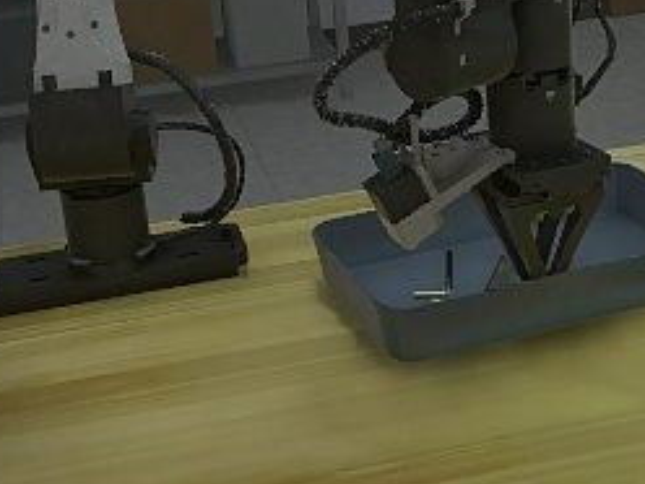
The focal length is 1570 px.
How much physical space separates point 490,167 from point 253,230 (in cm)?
33.6

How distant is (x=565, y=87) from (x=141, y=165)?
0.329m

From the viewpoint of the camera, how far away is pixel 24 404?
3.385ft

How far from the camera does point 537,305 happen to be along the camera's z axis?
1.033 metres

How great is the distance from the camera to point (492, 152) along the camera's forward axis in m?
0.996

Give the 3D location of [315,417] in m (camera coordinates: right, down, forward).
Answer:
(-0.004, 0.108, 0.974)

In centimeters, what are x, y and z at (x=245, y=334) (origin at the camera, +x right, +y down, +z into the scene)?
(-5.3, 6.4, 109.6)

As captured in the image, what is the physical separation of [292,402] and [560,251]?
201 mm

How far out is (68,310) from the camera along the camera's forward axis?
116.4cm

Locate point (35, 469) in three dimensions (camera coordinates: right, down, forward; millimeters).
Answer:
(-170, 135, 951)

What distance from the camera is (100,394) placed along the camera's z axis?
1.034 metres

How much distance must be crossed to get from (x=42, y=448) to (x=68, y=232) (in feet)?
0.786

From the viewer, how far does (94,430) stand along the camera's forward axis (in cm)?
98.9

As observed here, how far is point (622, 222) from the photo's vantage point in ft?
3.959

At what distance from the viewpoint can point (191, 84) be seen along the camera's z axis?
114.8cm

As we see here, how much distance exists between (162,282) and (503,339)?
280mm

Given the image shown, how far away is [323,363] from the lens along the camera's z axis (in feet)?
3.419
